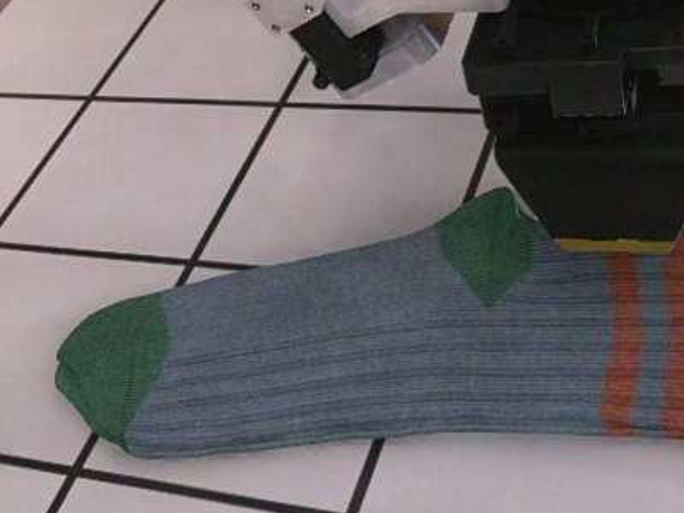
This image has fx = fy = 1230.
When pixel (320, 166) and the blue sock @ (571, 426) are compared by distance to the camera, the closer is the blue sock @ (571, 426).
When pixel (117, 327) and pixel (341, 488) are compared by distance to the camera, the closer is pixel (341, 488).
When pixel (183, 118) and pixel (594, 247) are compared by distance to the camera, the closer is pixel (594, 247).
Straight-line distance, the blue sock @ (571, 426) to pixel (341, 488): 0.074 m.
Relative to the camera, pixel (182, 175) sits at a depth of 0.520 m.
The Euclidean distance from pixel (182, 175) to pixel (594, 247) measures 0.211 m.
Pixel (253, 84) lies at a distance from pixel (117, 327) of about 0.159 m.
